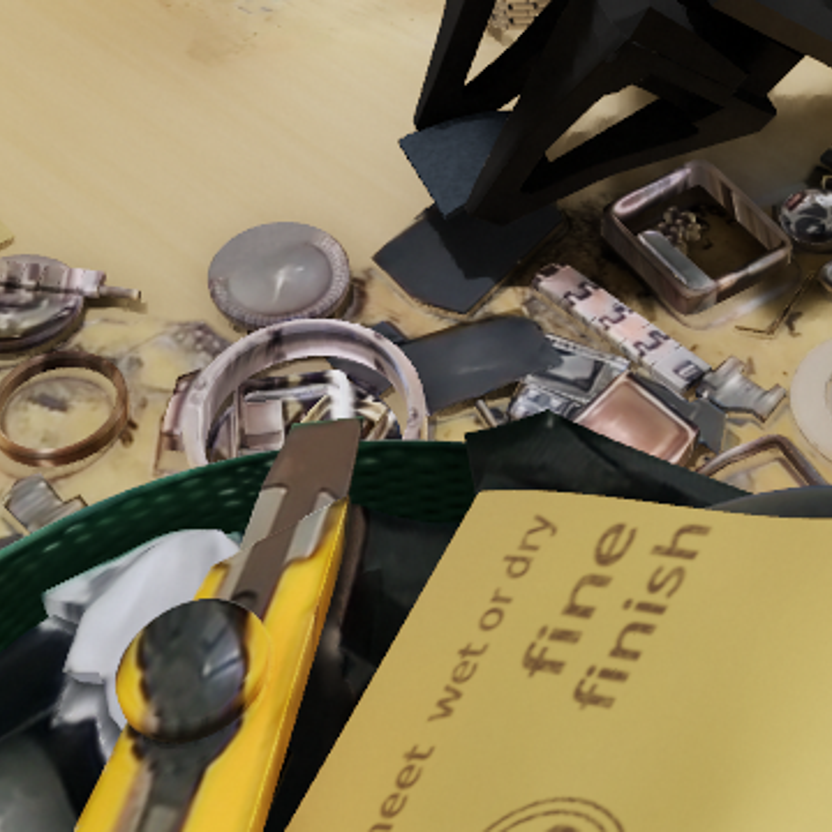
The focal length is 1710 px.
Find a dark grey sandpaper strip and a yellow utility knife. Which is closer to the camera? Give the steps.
Dark grey sandpaper strip: pixel (461, 357), depth ≈ 45.6 cm
Yellow utility knife: pixel (186, 692), depth ≈ 30.2 cm
Compare the depths: 30.2 < 45.6
Answer: yellow utility knife
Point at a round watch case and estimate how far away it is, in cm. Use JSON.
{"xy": [19, 301], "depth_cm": 46.7}
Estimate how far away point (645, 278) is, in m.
0.475
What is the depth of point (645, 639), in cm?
29.4
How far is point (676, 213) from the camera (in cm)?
48.6
